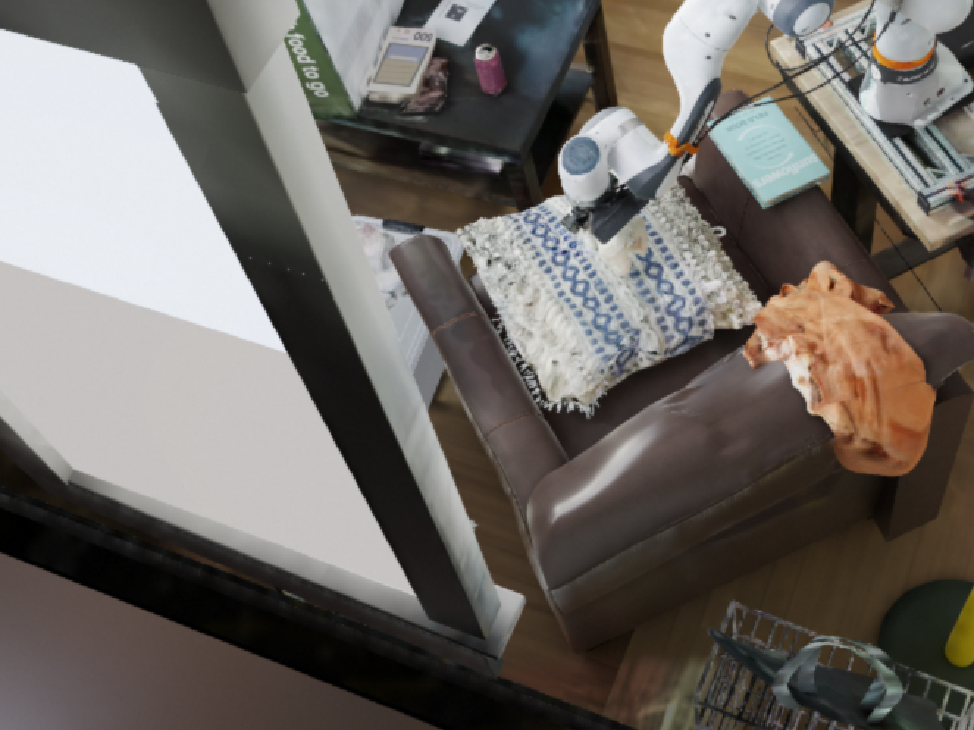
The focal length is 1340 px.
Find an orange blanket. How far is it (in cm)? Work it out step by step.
Pixel: (839, 381)
Opposite edges: (809, 412), (896, 332)
Apparent span = sqrt((896 - 809)^2 + (412 - 332)^2) = 118 px
True span ≈ 21.4 cm
Depth = focal length * true span / apparent span = 1340 * 21.4 / 118 = 243.0 cm
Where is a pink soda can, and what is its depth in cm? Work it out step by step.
Pixel: (492, 74)
Opposite edges: (483, 44), (496, 93)
Apparent span = sqrt((496 - 483)^2 + (93 - 44)^2) = 51 px
True span ≈ 12.7 cm
Depth = focal length * true span / apparent span = 1340 * 12.7 / 51 = 333.7 cm
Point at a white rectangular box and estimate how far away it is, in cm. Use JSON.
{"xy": [404, 72], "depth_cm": 327.6}
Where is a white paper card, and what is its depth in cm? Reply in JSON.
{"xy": [450, 21], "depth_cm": 342.1}
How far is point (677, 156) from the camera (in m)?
2.328
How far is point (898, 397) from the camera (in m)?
2.293
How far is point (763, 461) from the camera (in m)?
2.299
